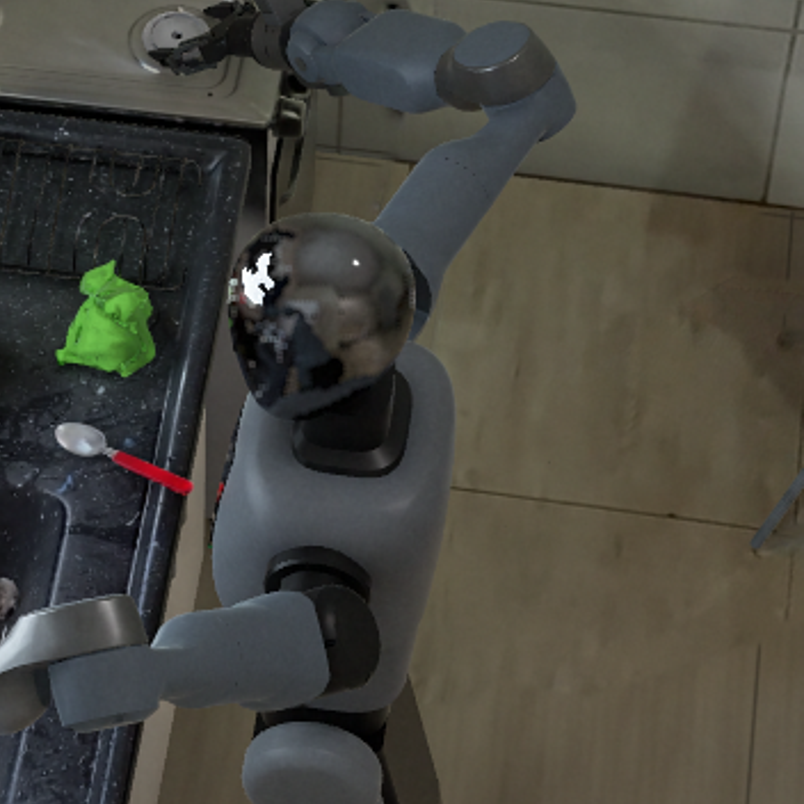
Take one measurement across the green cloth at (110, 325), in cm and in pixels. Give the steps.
Physical size ≈ 10.4 cm
Edges: (103, 370), (119, 278)
Size in the image = sqrt((119 - 103)^2 + (370 - 278)^2) = 93 px
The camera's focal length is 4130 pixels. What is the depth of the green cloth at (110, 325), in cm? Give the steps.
Depth = focal length * physical size / size in the image = 4130 * 10.4 / 93 = 461.8 cm
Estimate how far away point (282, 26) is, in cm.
469.2
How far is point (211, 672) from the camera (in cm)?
369.5
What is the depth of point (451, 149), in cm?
425.7
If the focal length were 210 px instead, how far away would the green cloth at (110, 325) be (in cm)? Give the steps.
Depth = focal length * physical size / size in the image = 210 * 10.4 / 93 = 23.5 cm
